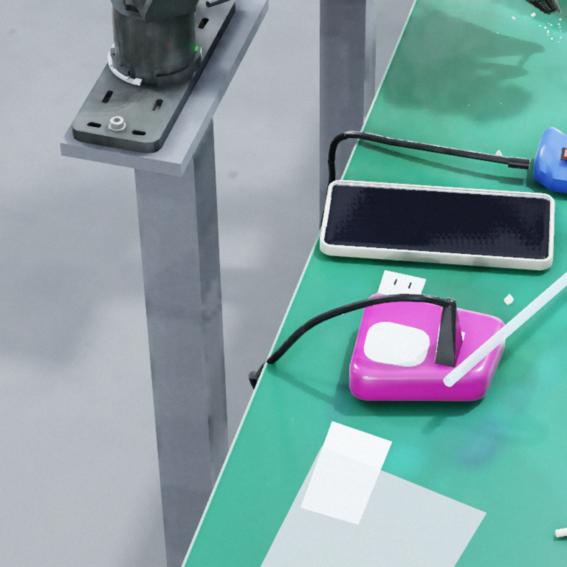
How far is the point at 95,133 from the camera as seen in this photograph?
147.0cm

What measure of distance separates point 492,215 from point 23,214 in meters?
1.233

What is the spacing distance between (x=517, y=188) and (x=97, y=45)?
57.45 inches

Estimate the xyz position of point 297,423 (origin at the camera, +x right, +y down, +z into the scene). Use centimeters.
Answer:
(0.9, 9.0, 128.3)

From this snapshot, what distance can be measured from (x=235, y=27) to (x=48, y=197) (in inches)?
40.59

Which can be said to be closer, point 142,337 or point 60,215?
point 142,337

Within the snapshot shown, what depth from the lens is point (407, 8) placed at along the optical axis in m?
2.879

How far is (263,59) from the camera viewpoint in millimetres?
2792

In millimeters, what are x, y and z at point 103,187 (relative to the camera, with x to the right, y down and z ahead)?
(-233, -124, 2589)

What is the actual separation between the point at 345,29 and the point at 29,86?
0.738 metres

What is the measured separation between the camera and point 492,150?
1.488m

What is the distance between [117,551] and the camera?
7.014 feet

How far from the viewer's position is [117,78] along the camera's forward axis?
4.985 ft

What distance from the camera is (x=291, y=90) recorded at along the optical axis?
2738 millimetres

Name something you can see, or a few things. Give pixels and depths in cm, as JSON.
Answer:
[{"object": "black cable", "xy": [522, 164], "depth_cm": 145.1}, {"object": "black smartphone", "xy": [495, 215], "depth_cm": 141.7}]

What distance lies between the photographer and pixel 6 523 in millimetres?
2170

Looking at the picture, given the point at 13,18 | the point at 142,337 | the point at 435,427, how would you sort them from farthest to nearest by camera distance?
1. the point at 13,18
2. the point at 142,337
3. the point at 435,427

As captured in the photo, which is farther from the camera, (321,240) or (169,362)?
(169,362)
